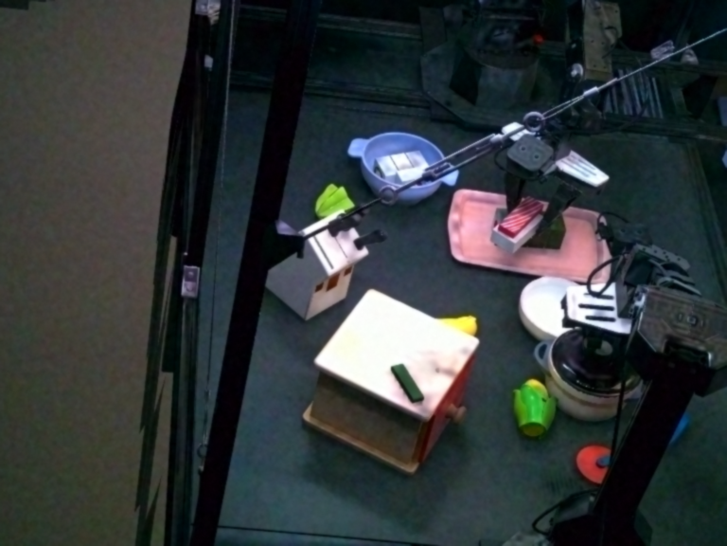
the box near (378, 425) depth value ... 189 cm
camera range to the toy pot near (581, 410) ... 200 cm
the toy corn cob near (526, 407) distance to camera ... 197 cm
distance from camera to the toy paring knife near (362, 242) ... 200 cm
